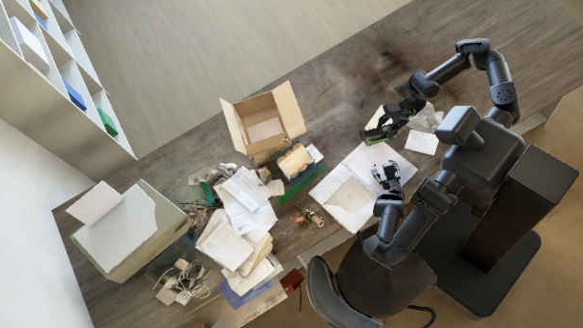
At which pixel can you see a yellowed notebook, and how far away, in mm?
(262, 239), 2446 mm

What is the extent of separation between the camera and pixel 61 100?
2.88 metres

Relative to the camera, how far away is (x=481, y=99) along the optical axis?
2.57 m

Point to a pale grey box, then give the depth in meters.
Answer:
(151, 222), 2.403 meters

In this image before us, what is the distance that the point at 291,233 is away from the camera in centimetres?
246.9

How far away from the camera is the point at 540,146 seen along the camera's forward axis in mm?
3365

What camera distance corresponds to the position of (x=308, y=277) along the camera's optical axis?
2343 mm

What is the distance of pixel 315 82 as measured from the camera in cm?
275.7

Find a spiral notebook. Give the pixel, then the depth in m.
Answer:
(225, 255), 2.419 m

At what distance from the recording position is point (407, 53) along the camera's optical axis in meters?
2.73

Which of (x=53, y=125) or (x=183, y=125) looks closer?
(x=53, y=125)

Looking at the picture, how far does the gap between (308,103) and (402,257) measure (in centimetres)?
107.3

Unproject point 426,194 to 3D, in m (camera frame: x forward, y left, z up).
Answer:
(1.891, -0.492, -0.113)

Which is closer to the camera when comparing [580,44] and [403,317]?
[580,44]

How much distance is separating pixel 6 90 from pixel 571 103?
11.118 feet

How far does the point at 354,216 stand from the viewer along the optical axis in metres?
2.43

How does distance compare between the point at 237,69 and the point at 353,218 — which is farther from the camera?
the point at 237,69

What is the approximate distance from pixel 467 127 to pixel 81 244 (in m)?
1.78

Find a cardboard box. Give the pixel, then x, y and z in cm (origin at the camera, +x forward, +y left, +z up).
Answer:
(288, 119), at (251.3, 1.4, 21.5)

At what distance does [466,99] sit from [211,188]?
1.34m

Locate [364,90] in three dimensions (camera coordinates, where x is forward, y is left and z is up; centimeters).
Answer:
(269.1, -38.0, 38.2)
